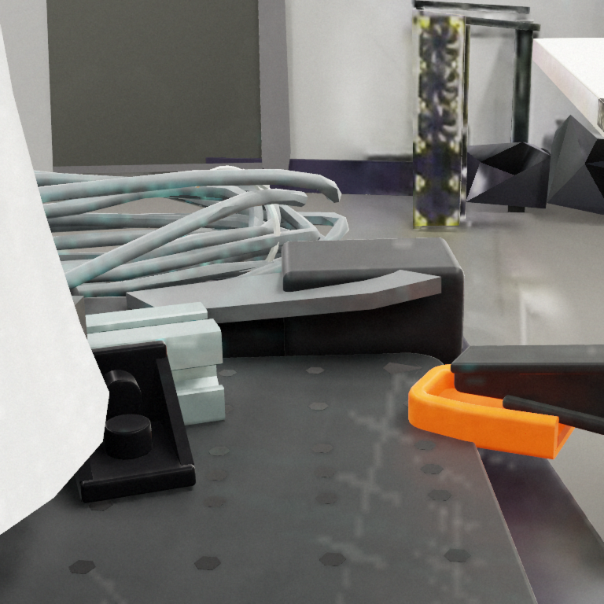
camera-to-pixel 289,221 minus camera-to-pixel 162,348? A rough figure will do.

Approximately 7 in.

From where the camera sits, does pixel 135,543 lie nearer than pixel 7,326? (yes/no)

No.

the depth at pixel 38,550? A rough figure will do.

It's roughly 9 in from the lens.

